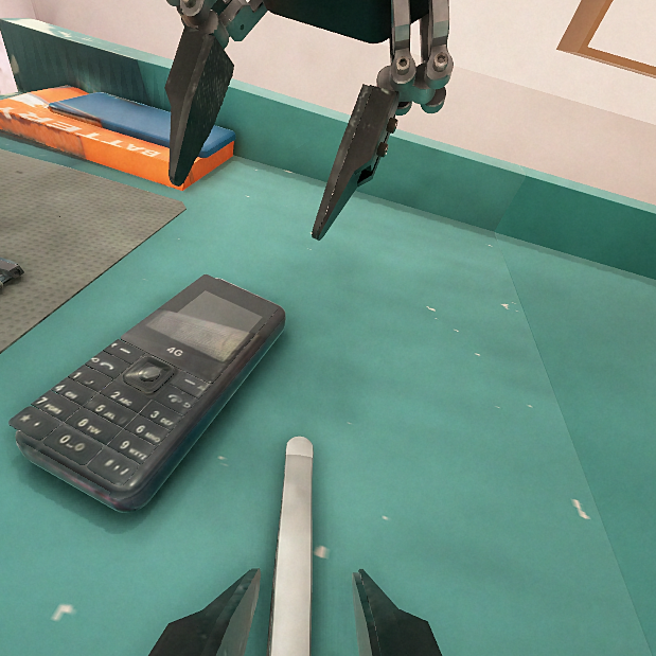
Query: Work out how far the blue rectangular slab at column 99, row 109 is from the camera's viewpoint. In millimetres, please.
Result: Roughly 355 mm from the viewpoint.
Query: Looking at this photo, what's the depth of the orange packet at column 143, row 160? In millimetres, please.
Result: Approximately 320 mm.
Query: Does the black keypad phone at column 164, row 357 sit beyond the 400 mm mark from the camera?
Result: No
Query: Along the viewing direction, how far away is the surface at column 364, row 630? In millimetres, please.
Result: Somewhere near 73 mm.
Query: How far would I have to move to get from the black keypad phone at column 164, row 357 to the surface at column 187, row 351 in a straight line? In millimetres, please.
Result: Around 10 mm, point to point.
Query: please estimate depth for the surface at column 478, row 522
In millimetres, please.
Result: It's 152 mm away.
